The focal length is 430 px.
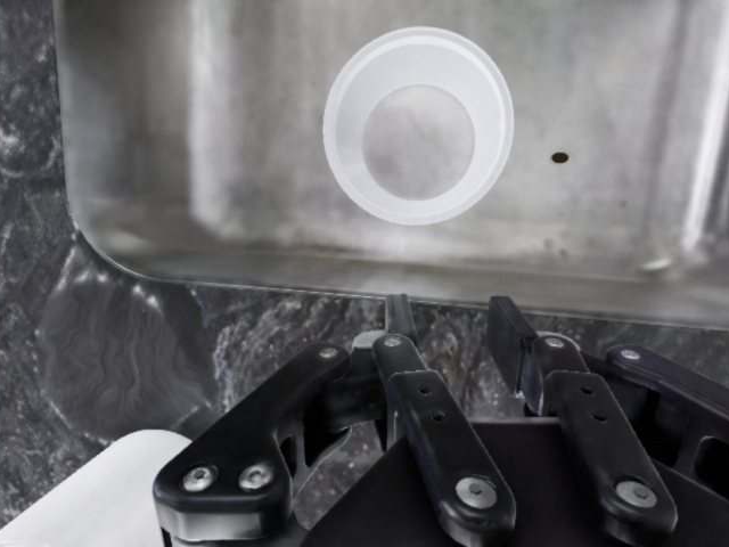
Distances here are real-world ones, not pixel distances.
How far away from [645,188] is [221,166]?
329 mm

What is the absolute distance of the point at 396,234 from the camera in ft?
1.138

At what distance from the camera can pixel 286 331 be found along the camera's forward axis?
231 millimetres

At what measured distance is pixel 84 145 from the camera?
241 mm

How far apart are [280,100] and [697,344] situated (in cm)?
31.6

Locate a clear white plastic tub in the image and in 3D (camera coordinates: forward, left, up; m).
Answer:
(436,63), at (0.292, -0.049, 0.142)

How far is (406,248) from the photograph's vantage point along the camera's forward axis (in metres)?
0.341

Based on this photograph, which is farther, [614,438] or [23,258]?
[23,258]

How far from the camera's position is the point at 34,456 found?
268 mm

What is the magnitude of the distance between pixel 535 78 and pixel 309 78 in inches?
6.77

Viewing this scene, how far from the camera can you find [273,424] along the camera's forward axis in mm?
90

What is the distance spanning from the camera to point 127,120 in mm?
272

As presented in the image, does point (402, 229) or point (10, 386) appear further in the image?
point (402, 229)

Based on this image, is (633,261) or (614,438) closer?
(614,438)

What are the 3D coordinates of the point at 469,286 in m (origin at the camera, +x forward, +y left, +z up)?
(0.256, -0.062, -0.008)

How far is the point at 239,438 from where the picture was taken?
3.37 inches

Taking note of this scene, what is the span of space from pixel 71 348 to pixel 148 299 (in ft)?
0.194

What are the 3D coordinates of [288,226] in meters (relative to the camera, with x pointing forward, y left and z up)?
(0.358, 0.062, 0.039)
